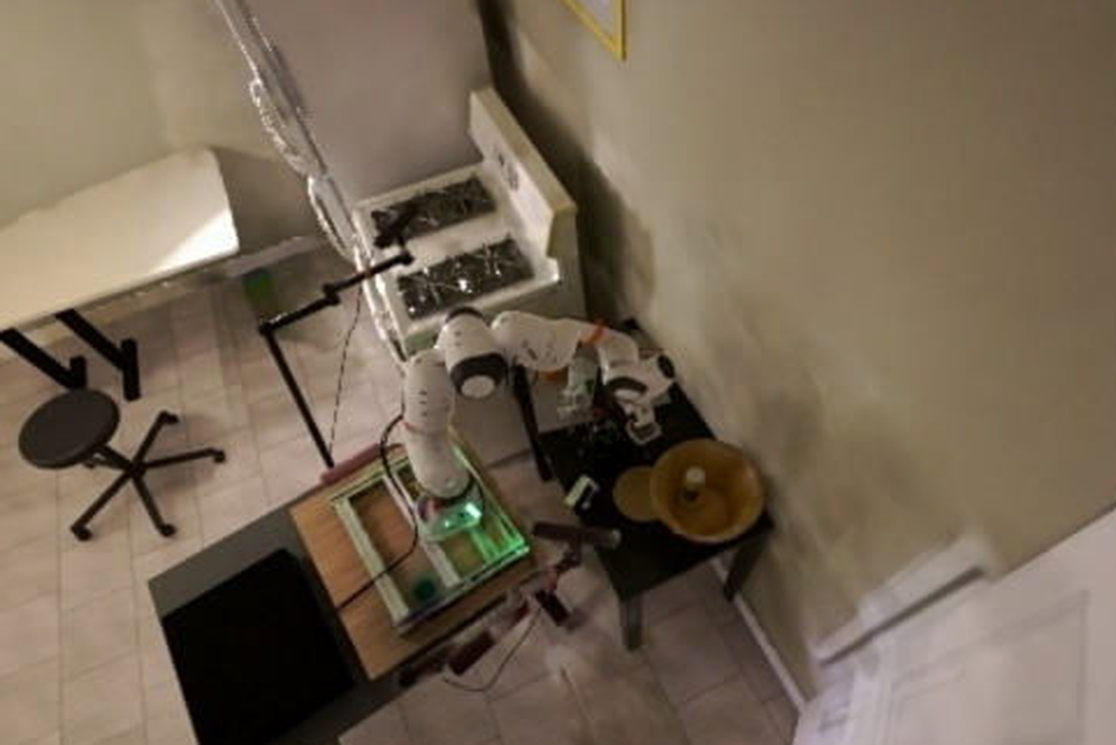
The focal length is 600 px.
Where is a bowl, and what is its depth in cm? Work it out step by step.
Pixel: (722, 490)
Edges: (649, 490), (765, 490)
Apparent span = 765 - 649 = 116 px
Actual span ≈ 30.9 cm
Distance = focal length · actual span / apparent span = 600 · 30.9 / 116 = 159.8 cm
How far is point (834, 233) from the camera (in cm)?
100.5
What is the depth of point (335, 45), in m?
1.898
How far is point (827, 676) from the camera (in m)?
1.808
